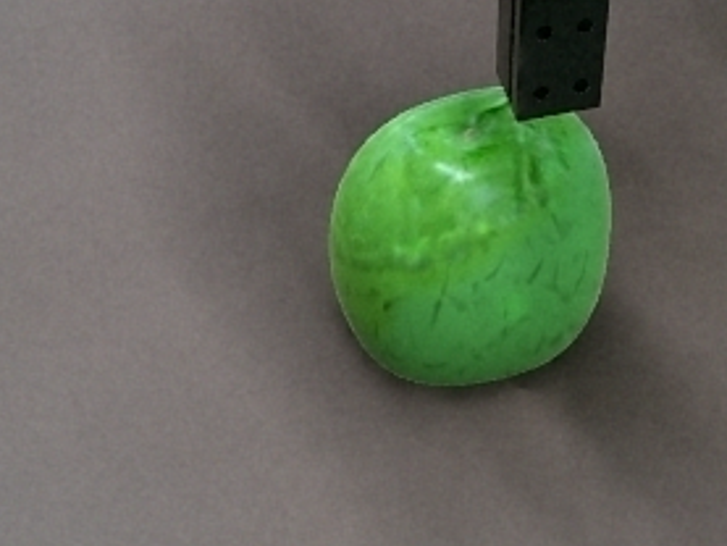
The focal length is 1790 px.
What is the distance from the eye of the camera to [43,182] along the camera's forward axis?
1.830 feet

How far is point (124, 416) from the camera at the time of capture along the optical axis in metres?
0.495

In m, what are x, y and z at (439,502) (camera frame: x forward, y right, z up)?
(0.472, 0.020, -0.060)

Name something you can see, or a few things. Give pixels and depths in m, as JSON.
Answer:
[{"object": "green fruit", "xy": [442, 266], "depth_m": 0.457}]

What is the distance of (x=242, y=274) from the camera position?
1.735ft

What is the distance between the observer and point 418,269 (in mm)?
458

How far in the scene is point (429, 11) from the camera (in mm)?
607

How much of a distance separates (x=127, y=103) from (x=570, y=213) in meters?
0.181

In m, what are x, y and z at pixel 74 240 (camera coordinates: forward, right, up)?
(0.541, -0.087, 0.010)

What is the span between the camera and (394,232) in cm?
45.7

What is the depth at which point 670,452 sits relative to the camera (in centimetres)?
47.9

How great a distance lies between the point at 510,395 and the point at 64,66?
19.9 cm

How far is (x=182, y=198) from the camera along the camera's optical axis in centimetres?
55.1
